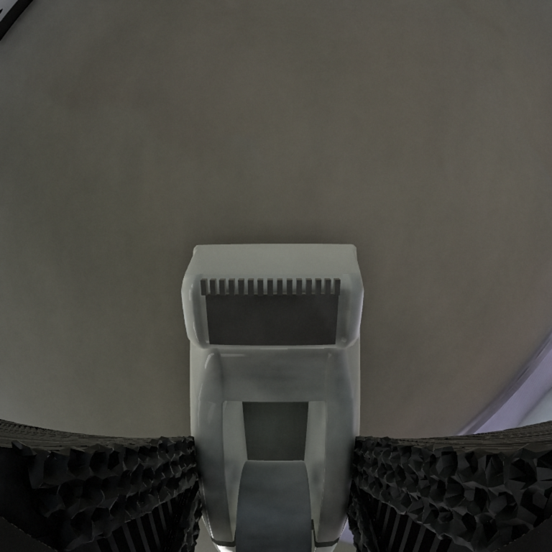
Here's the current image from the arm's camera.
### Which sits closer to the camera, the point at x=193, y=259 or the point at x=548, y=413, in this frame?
The point at x=193, y=259.

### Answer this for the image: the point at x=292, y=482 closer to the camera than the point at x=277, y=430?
Yes.

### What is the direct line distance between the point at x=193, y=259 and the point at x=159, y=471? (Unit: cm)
4.5 cm.

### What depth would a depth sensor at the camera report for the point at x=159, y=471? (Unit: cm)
4.1 cm.

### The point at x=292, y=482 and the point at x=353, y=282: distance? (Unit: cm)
5.6 cm.

